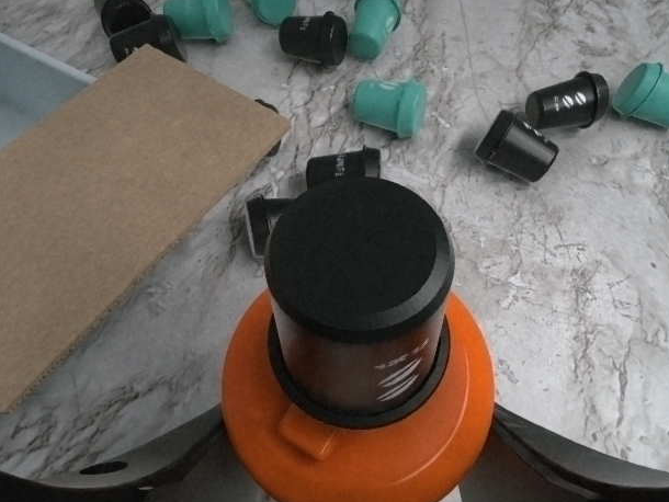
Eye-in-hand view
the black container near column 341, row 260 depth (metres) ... 0.053
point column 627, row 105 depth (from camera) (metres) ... 0.276
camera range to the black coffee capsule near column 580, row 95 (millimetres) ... 262
